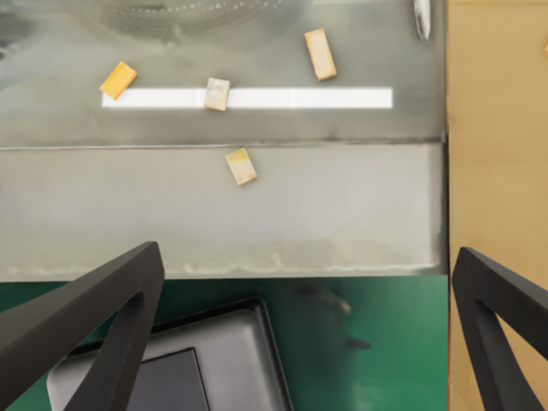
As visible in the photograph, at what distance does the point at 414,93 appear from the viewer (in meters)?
0.216

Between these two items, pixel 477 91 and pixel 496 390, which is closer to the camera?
pixel 496 390

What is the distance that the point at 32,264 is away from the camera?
23.9 centimetres

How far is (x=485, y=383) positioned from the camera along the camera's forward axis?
0.310ft

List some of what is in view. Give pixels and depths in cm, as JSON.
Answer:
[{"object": "beige rectangular block", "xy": [244, 164], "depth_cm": 22.5}]

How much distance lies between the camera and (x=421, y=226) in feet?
0.717

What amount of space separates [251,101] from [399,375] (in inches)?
37.53

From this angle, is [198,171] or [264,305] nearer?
[198,171]

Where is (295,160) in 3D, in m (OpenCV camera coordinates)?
(0.013, -0.028, 0.226)

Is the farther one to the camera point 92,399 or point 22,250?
point 22,250

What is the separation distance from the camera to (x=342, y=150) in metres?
0.224

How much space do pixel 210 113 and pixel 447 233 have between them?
15.5 cm

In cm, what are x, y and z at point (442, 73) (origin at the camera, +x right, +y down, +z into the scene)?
(10.0, -7.9, 21.5)

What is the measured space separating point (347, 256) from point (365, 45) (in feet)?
0.416

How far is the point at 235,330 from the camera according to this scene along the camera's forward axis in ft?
2.688

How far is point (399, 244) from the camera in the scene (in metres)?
0.219

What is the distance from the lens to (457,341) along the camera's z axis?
0.208 meters

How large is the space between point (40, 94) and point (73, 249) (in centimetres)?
9.5
